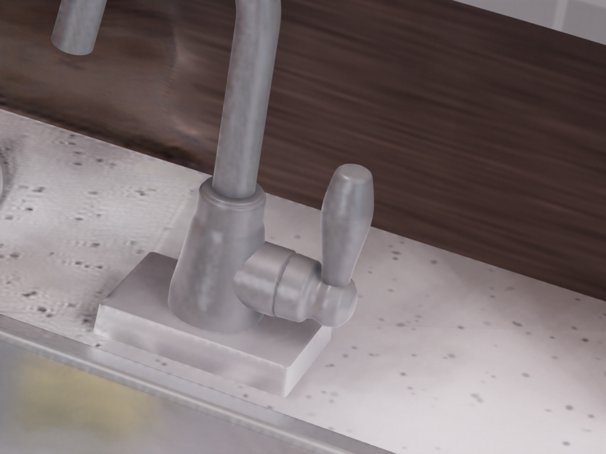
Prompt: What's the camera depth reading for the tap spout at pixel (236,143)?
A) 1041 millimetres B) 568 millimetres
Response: A) 1041 millimetres

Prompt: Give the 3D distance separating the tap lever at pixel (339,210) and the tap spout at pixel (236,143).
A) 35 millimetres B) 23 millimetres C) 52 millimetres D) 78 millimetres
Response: C) 52 millimetres

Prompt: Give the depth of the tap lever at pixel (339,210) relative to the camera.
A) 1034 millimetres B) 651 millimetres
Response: A) 1034 millimetres

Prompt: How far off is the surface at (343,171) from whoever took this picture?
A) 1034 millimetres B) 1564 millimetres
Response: A) 1034 millimetres

